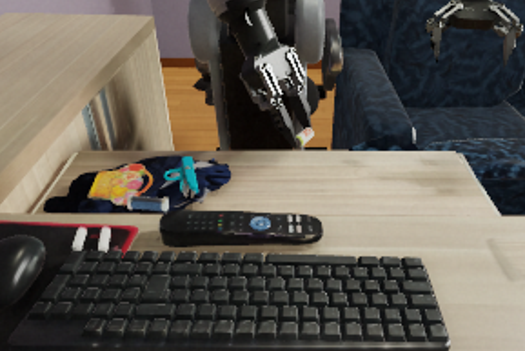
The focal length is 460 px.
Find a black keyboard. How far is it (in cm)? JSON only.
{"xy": [140, 330], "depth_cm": 40.5}
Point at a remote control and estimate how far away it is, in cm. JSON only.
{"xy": [235, 230], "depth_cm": 53.3}
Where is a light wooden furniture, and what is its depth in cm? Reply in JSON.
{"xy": [138, 111], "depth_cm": 125.0}
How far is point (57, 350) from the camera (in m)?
0.398
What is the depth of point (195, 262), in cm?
49.0
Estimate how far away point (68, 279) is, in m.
0.459
